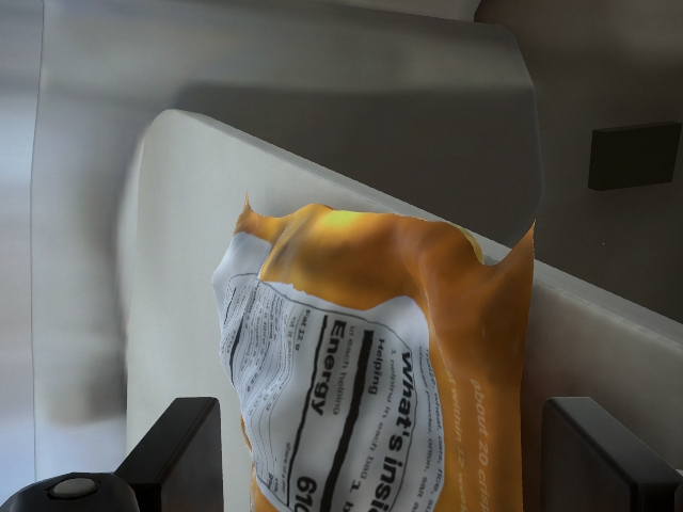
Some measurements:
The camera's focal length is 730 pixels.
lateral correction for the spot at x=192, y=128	Left.
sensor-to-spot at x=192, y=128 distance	12.3 inches.
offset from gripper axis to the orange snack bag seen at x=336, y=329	Left by 0.3 inches, then up by 0.5 inches.
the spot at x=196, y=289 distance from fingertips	8.2 inches.
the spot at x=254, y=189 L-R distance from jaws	Left by 1.5 inches.
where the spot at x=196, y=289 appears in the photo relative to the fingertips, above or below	Above.
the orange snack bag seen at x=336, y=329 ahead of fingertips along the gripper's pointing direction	1.6 inches.
